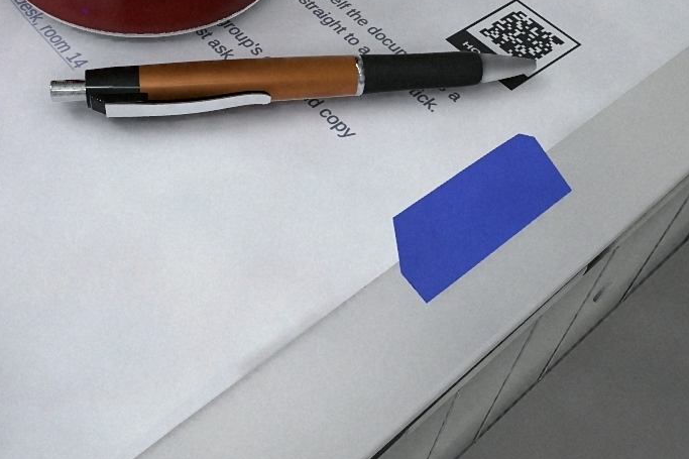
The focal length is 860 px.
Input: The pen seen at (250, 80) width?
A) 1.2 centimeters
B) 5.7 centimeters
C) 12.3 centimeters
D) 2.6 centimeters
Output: A) 1.2 centimeters
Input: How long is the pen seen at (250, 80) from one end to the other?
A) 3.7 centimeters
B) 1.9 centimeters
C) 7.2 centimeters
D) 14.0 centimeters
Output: D) 14.0 centimeters
